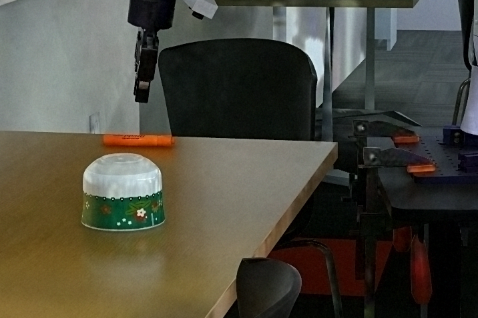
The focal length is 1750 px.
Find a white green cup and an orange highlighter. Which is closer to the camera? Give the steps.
White green cup: pixel (134, 200), depth: about 241.3 cm
Orange highlighter: pixel (122, 142), depth: about 298.1 cm
Depths: 241.3 < 298.1
Answer: white green cup
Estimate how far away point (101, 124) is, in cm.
432.2
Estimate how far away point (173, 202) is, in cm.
258.0
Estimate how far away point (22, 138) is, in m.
3.066
